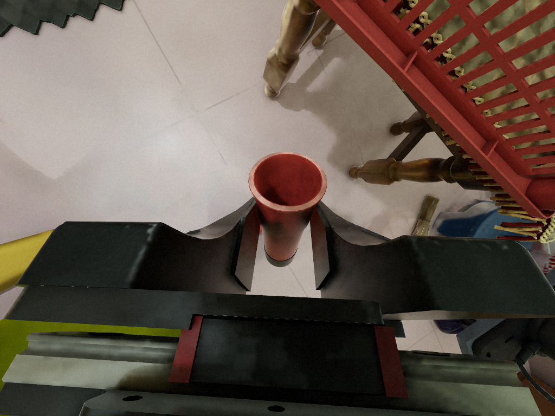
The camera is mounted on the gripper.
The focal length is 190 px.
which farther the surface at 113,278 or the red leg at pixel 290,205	red leg at pixel 290,205
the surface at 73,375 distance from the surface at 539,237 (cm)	51
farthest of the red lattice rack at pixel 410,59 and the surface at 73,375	red lattice rack at pixel 410,59
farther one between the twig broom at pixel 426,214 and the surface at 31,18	twig broom at pixel 426,214
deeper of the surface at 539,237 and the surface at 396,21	surface at 539,237
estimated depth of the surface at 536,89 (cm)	13
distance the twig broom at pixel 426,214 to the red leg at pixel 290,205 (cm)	88
